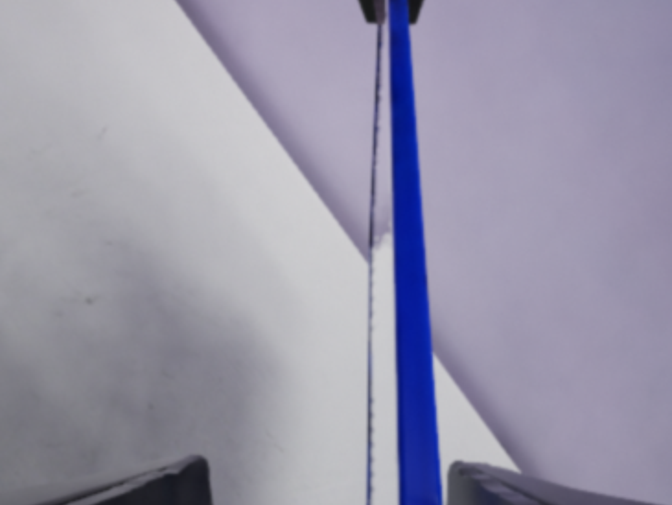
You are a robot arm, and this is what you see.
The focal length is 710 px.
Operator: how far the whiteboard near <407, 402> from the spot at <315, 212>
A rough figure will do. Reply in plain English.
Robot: My estimate is 53 cm.
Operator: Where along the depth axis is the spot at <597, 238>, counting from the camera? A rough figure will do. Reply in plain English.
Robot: The camera is 57 cm from the spot at <597, 238>.
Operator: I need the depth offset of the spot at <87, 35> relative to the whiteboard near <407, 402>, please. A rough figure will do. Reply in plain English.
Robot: The spot at <87, 35> is farther by 42 cm.
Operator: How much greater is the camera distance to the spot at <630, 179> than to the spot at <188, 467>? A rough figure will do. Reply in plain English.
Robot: About 44 cm.
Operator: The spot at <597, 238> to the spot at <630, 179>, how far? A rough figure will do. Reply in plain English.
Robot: approx 5 cm
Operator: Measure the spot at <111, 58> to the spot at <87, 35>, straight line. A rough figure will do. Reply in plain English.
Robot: approx 2 cm
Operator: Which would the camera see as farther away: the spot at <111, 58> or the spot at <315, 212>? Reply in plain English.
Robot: Looks like the spot at <315, 212>.
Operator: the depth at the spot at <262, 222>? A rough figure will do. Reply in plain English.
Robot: Somewhere near 56 cm.
